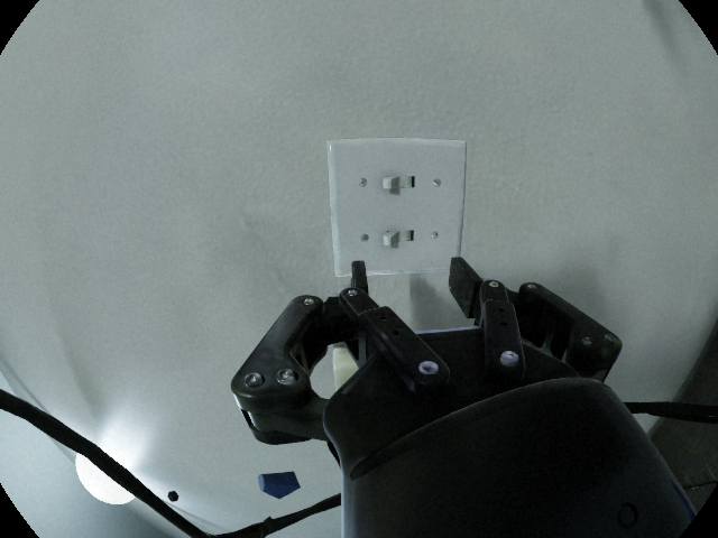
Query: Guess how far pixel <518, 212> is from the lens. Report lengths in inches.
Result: Depth: 9.3 inches.
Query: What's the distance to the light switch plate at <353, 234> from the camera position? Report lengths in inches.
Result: Roughly 9.4 inches.
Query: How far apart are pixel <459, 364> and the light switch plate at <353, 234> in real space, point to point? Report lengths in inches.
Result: I'd say 6.7 inches.
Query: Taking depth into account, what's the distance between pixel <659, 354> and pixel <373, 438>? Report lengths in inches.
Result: Somewhere around 29.6 inches.
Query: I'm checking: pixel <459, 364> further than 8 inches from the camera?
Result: no
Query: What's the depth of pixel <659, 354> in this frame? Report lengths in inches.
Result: Around 14.6 inches.
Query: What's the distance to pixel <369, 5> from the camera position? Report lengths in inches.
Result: Around 6.4 inches.
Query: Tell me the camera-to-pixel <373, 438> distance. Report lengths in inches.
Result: Estimated at 2.4 inches.
